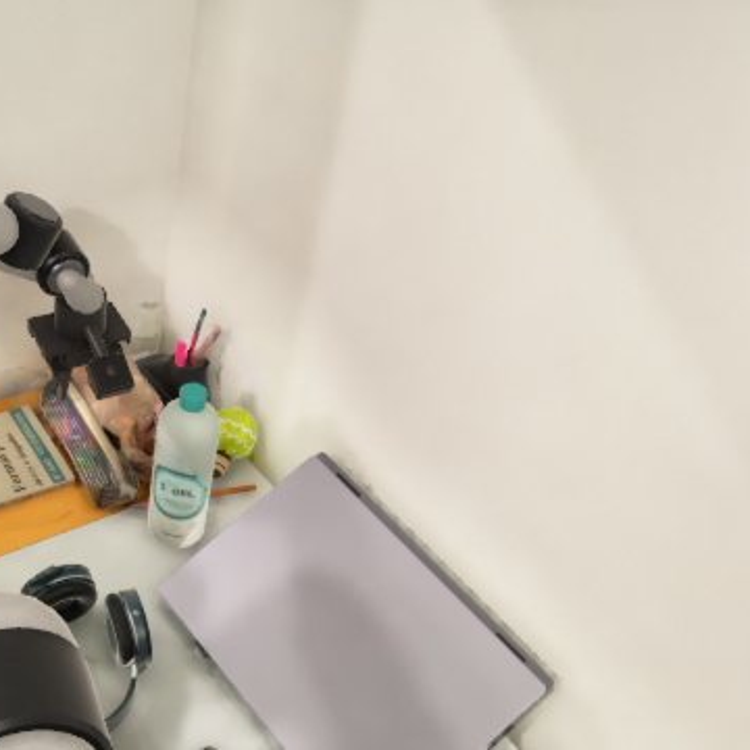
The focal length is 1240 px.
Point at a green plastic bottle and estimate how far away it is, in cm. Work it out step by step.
Position in the image: (180, 463)
Endpoints: (152, 470), (212, 477)
Size in the image = sqrt((212 - 152)^2 + (477 - 470)^2) = 60 px
Actual size ≈ 6.6 cm
Distance from the camera = focal length * actual size / size in the image = 1240 * 6.6 / 60 = 136.4 cm
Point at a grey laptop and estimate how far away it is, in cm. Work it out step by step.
Position in the image: (353, 603)
Endpoints: (266, 727), (434, 560)
Size in the image = sqrt((434 - 266)^2 + (727 - 560)^2) = 237 px
Actual size ≈ 23.9 cm
Distance from the camera = focal length * actual size / size in the image = 1240 * 23.9 / 237 = 125.0 cm
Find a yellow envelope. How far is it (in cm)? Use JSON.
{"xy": [1, 540], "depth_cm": 138.9}
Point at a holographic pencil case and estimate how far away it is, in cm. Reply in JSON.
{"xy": [98, 478], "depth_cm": 144.2}
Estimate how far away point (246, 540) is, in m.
1.345
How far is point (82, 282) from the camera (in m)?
1.296
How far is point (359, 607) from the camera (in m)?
1.268
